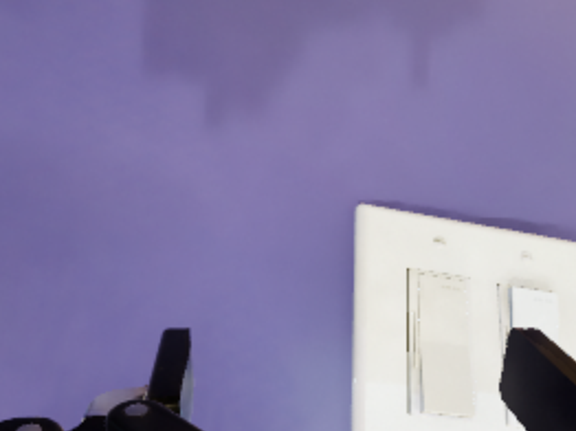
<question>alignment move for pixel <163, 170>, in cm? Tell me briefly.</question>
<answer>6.0 cm left and 3.2 cm up in the gripper's frame.</answer>
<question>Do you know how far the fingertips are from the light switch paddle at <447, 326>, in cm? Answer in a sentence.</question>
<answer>Distance is 10.8 cm.</answer>
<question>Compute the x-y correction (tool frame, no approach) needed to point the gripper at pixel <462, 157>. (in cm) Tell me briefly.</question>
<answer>About 8.7 cm right and 3.0 cm up.</answer>
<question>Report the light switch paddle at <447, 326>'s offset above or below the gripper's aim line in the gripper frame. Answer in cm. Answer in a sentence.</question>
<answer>In gripper coordinates, the vertical correction needed to align with the light switch paddle at <447, 326> is 3.4 cm down.</answer>
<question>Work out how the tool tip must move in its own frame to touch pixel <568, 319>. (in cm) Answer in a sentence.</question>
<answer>Using the gripper's own axes, the move from the fingertips to pixel <568, 319> is 12.6 cm right, 3.8 cm down and 9.4 cm forward.</answer>
